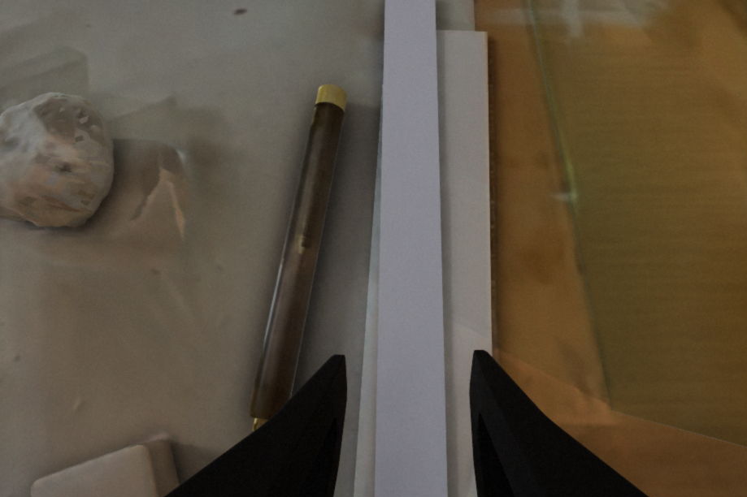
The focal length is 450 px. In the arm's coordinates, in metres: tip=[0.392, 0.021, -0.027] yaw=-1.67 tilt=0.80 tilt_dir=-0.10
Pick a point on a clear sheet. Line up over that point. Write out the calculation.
Clear sheet: at (666, 121)
Spot straight below the gripper: (408, 377)
Error right in the image: about 0.109 m
Error up in the image: about 0.109 m
Image right, in the arm's axes = (cos(yaw), sin(yaw)) = (cos(-1.67), sin(-1.67)) = (-0.099, -0.995)
Image up, in the arm's axes = (-sin(yaw), cos(yaw)) = (0.995, -0.099)
Move = error right * image right + error up * image up = 0.109 * (-0.099, -0.995) + 0.109 * (0.995, -0.099) = (0.098, -0.119) m
Target = tip + move = (0.392, 0.021) + (0.098, -0.119) = (0.490, -0.098) m
Distance to move = sqrt(0.098^2 + (-0.119)^2) = 0.154 m
Lined up before the move (within 0.02 m)? 0.154 >= 0.02, so no
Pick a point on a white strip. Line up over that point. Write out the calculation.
White strip: at (406, 183)
Spot straight below the gripper: (408, 377)
Error right in the image: about -0.003 m
Error up in the image: about 0.075 m
Image right, in the arm's axes = (cos(yaw), sin(yaw)) = (cos(-1.67), sin(-1.67)) = (-0.099, -0.995)
Image up, in the arm's axes = (-sin(yaw), cos(yaw)) = (0.995, -0.099)
Move = error right * image right + error up * image up = -0.003 * (-0.099, -0.995) + 0.075 * (0.995, -0.099) = (0.075, -0.004) m
Target = tip + move = (0.392, 0.021) + (0.075, -0.004) = (0.467, 0.017) m
Distance to move = sqrt(0.075^2 + (-0.004)^2) = 0.075 m
Lined up before the move (within 0.02 m)? 0.075 >= 0.02, so no
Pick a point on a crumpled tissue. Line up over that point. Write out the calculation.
Crumpled tissue: at (35, 140)
Spot straight below the gripper: (408, 377)
Error right in the image: about -0.129 m
Error up in the image: about 0.073 m
Image right, in the arm's axes = (cos(yaw), sin(yaw)) = (cos(-1.67), sin(-1.67)) = (-0.099, -0.995)
Image up, in the arm's axes = (-sin(yaw), cos(yaw)) = (0.995, -0.099)
Move = error right * image right + error up * image up = -0.129 * (-0.099, -0.995) + 0.073 * (0.995, -0.099) = (0.085, 0.121) m
Target = tip + move = (0.392, 0.021) + (0.085, 0.121) = (0.477, 0.142) m
Distance to move = sqrt(0.085^2 + 0.121^2) = 0.148 m
Lined up before the move (within 0.02 m)? 0.148 >= 0.02, so no
